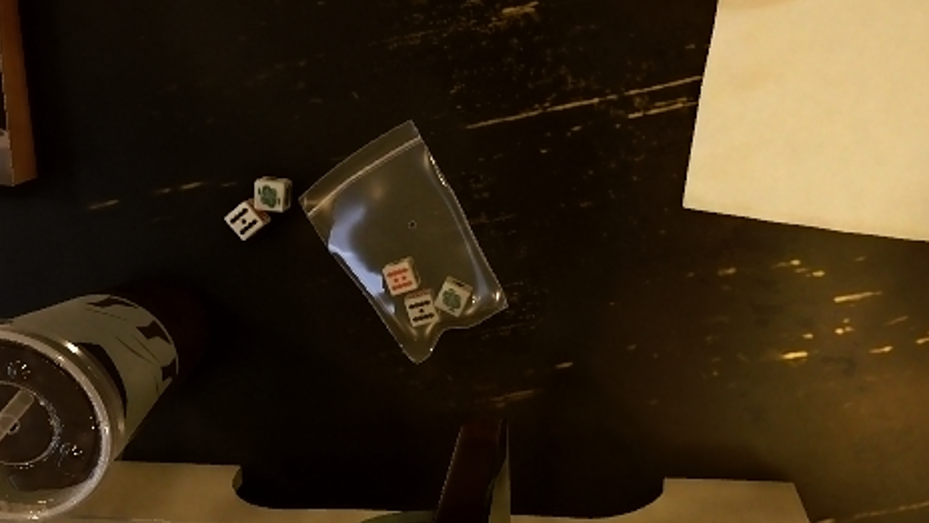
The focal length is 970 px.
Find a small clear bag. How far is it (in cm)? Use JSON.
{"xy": [423, 241], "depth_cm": 53.3}
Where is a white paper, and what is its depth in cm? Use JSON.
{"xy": [817, 119], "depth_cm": 52.8}
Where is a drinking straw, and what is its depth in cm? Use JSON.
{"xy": [1, 427], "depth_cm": 40.8}
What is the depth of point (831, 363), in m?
0.57
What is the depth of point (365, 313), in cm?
56.0
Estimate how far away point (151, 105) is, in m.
0.52
